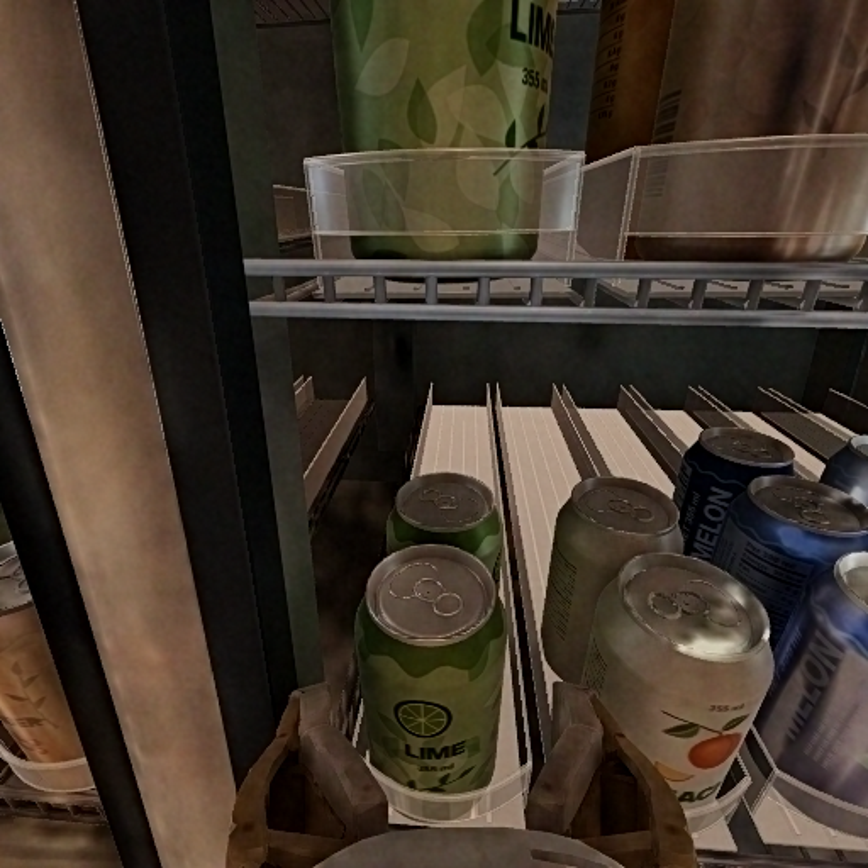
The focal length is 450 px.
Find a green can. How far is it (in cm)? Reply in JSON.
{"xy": [445, 695], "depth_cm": 16.8}
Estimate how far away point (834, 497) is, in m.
0.250
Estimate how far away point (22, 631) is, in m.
0.181
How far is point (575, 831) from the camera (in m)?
0.099
